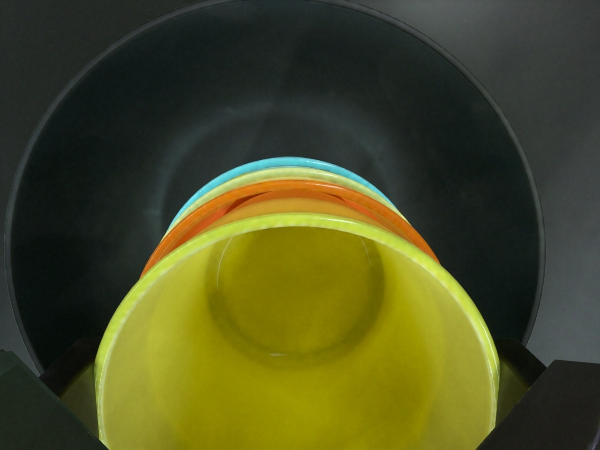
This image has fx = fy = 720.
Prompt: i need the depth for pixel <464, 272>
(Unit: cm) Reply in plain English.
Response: The distance between the lens and pixel <464, 272> is 27.1 centimeters.

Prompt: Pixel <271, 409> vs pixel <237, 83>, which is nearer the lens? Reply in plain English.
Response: Comparing pixel <271, 409> with pixel <237, 83>, the nearer to the camera is pixel <271, 409>.

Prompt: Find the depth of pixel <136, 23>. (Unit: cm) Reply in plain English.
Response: The estimated depth of pixel <136, 23> from the camera is 30.9 centimeters.

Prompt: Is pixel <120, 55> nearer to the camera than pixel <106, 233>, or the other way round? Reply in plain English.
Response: Between pixel <106, 233> and pixel <120, 55>, the lens is nearest to pixel <120, 55>.

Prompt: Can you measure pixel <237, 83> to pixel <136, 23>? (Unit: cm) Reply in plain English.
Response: Straight-line distance, pixel <237, 83> to pixel <136, 23>: 7.2 centimeters.

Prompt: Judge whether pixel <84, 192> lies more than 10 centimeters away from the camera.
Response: Yep

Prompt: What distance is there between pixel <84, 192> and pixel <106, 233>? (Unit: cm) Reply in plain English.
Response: A straight line from pixel <84, 192> to pixel <106, 233> would be 2.1 centimeters long.

